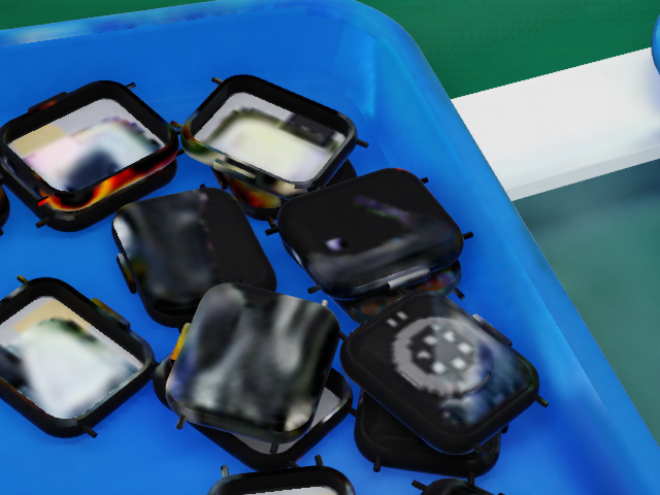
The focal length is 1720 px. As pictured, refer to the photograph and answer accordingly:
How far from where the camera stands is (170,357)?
0.413 meters

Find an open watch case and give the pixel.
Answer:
(268,154)

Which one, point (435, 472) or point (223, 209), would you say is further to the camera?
point (223, 209)

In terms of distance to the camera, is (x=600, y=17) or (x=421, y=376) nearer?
(x=421, y=376)

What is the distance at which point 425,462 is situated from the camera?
1.344ft

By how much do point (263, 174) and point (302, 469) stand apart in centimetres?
9.3

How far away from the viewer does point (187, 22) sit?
49.4cm

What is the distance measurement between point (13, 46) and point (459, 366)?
0.527 feet

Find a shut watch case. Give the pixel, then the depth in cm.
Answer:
(446, 395), 40.6 cm

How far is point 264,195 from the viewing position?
1.529 ft

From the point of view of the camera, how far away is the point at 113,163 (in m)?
0.464

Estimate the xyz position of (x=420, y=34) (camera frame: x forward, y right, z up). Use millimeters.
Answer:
(559, 29, 69)

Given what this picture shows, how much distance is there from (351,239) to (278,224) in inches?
0.78

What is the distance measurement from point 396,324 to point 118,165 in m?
0.095

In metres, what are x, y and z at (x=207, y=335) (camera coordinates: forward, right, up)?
(0.414, -0.029, -0.021)

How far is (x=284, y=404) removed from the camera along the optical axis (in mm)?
402

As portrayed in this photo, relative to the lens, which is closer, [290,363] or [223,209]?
[290,363]

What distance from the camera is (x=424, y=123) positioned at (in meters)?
0.479

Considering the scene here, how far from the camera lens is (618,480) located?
40.2 cm
